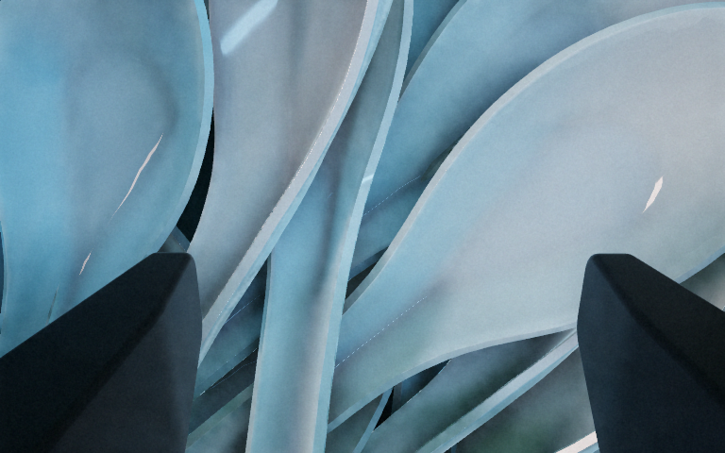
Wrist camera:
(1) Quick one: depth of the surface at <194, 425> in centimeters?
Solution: 15.3 cm.
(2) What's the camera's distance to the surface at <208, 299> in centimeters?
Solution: 13.4 cm.
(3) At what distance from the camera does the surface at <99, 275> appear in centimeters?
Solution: 15.2 cm.
